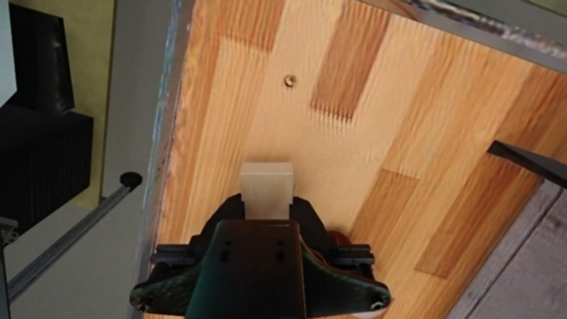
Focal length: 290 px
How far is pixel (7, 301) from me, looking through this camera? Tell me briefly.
Looks like 0.215 meters.
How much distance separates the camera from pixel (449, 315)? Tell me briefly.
Around 0.246 meters.
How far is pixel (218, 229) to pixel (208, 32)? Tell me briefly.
~0.122 meters
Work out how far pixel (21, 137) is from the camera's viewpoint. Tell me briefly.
0.433 meters.
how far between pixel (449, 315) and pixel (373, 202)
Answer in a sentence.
It comes to 0.131 meters.
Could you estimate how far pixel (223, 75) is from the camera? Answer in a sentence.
It's roughly 0.180 meters from the lens.
